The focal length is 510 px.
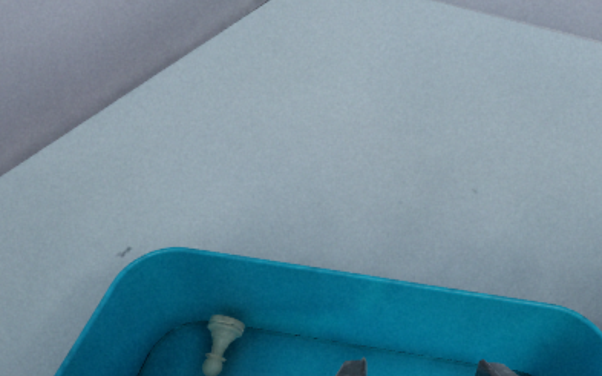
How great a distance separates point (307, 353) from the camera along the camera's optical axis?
232mm

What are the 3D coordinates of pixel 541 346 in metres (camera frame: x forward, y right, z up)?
(0.196, 0.099, -0.065)

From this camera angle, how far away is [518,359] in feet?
0.690

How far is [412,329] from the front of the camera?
0.211m

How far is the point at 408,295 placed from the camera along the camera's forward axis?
7.55 inches

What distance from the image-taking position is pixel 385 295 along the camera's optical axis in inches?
7.71

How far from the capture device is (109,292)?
0.636 feet

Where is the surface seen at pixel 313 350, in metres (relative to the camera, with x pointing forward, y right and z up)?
(0.233, 0.007, -0.074)

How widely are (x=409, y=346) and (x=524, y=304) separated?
6.2 cm

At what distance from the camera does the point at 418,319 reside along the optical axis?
0.204 m

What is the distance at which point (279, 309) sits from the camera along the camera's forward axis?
0.224 m

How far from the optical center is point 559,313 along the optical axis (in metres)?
0.177

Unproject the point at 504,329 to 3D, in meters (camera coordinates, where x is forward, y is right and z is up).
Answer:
(0.194, 0.082, -0.057)
